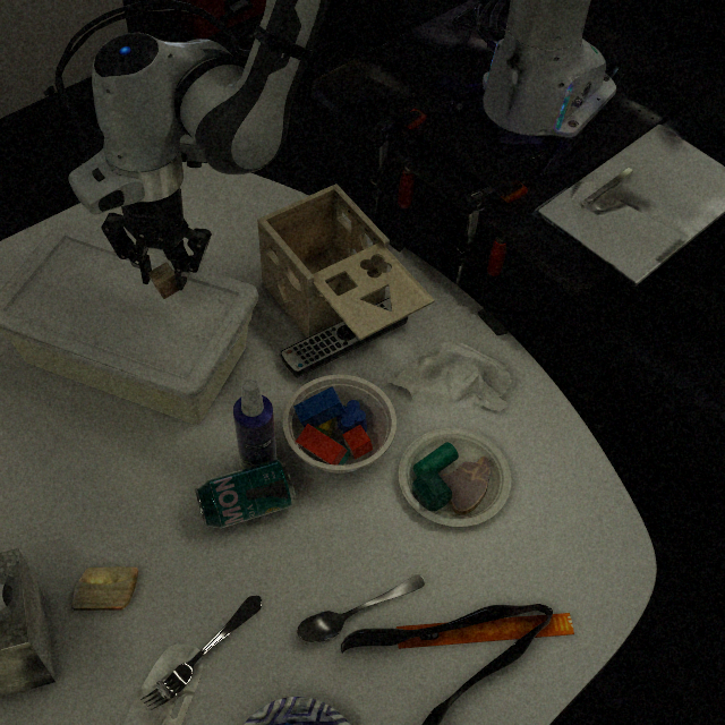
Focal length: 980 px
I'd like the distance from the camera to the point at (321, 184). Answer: About 2.75 metres
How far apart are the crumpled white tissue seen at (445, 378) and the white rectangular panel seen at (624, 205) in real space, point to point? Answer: About 0.37 metres
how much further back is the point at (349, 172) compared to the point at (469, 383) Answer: About 1.37 metres
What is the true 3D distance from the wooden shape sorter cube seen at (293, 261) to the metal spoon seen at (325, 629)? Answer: About 0.51 metres
